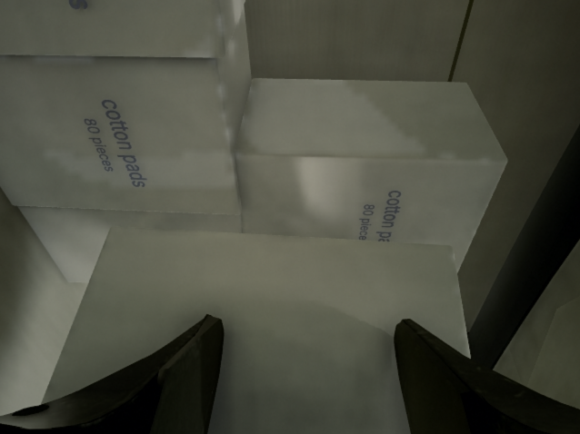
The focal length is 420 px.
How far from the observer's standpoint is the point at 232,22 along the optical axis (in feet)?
0.64

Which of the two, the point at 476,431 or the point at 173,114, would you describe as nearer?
the point at 476,431

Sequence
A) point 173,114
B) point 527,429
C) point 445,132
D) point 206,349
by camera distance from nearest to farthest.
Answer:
point 527,429 → point 206,349 → point 173,114 → point 445,132

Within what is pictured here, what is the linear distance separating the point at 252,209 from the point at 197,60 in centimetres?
9.8

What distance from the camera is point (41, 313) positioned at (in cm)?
29.8

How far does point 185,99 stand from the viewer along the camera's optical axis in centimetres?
20.3

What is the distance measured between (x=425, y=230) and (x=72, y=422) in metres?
0.23

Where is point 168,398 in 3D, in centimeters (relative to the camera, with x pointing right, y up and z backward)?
(-2.6, -4.0, -9.2)

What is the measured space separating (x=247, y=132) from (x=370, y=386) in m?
0.16

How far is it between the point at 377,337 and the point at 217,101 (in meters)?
0.13

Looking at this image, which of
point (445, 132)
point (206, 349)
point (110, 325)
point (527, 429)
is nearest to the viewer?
point (527, 429)

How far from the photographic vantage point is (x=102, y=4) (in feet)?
0.55

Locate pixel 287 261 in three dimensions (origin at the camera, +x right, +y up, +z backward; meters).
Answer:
(-0.001, -0.018, -0.167)

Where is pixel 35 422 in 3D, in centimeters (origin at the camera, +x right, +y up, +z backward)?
(-3.8, -3.1, -6.3)

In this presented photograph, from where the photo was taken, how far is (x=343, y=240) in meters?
0.17

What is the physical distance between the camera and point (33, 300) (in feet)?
0.95

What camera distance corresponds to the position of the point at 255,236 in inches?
6.86

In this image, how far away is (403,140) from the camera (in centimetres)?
23.8

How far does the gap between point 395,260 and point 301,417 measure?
6.9 cm

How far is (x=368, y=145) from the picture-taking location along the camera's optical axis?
0.767 feet

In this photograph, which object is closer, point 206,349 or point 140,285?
point 206,349

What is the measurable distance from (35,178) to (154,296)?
14.0 centimetres

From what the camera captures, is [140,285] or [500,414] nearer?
[500,414]
